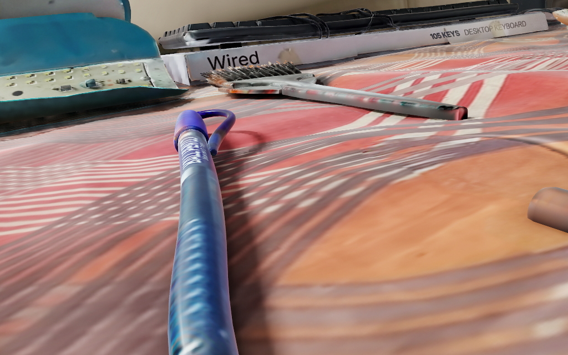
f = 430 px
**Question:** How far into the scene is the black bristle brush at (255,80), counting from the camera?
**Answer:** 26.5 cm

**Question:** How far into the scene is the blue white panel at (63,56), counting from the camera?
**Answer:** 31.9 cm

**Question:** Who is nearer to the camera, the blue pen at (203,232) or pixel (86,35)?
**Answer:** the blue pen at (203,232)

